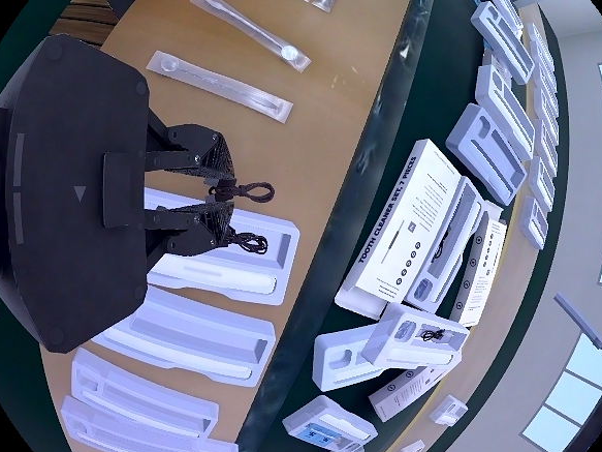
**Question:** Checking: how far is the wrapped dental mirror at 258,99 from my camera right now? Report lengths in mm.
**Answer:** 254

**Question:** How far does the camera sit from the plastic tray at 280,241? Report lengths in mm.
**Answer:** 297

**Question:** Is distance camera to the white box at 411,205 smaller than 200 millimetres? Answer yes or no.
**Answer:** No

